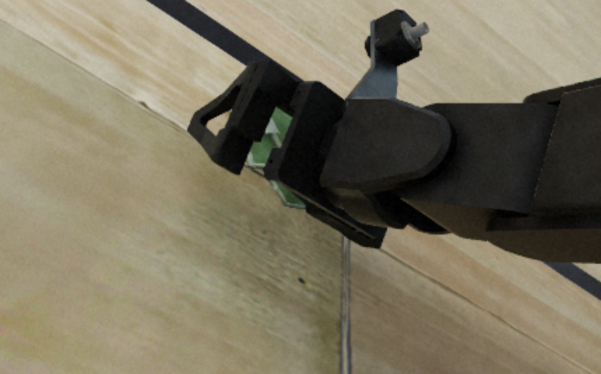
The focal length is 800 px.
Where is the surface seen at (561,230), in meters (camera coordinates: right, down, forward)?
(0.114, 0.019, 0.339)

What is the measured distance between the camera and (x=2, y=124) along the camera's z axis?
471 millimetres

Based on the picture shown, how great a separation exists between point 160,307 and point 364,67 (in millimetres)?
467

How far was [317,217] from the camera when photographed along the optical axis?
0.51 m

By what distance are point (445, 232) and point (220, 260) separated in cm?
14.2

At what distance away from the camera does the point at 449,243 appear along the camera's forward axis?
0.71 m

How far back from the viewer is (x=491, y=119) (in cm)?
39.6

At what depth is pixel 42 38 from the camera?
0.55 m

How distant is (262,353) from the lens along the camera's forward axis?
1.566ft

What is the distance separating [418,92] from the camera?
905 millimetres

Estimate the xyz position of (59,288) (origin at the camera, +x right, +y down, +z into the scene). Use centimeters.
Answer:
(-11.9, 5.0, 42.1)

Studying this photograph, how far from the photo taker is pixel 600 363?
746 millimetres

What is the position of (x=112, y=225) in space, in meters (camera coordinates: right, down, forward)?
(-0.105, 0.021, 0.472)

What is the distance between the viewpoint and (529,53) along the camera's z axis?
136.2 centimetres
